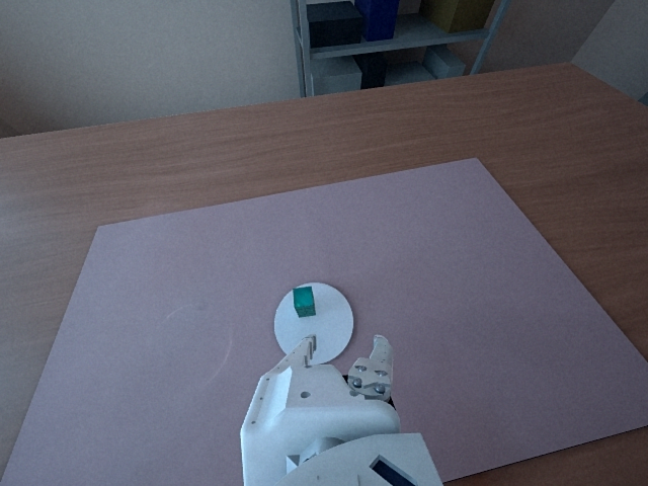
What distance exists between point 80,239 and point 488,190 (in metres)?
0.612

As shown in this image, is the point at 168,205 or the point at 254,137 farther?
the point at 254,137

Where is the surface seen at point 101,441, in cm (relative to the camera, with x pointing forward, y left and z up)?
(21.6, 20.4, -18.3)

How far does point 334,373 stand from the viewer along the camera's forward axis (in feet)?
0.368

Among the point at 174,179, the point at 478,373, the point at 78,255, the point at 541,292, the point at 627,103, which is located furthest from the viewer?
the point at 627,103

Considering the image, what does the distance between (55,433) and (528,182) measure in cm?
65.6

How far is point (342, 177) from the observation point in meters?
0.391

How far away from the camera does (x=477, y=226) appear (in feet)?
1.081

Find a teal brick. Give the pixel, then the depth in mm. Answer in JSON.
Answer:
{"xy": [301, 304], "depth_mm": 233}

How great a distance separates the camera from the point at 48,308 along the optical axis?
28.7 centimetres

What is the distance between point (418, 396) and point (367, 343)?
0.066m

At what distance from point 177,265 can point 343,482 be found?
0.313m

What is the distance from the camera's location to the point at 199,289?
0.292 meters

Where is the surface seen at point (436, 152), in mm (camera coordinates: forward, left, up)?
(417, -201, 161)

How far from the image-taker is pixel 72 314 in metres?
0.280

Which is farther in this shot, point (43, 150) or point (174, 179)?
point (43, 150)

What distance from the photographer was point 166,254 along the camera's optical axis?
1.049ft

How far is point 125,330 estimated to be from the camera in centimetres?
26.8
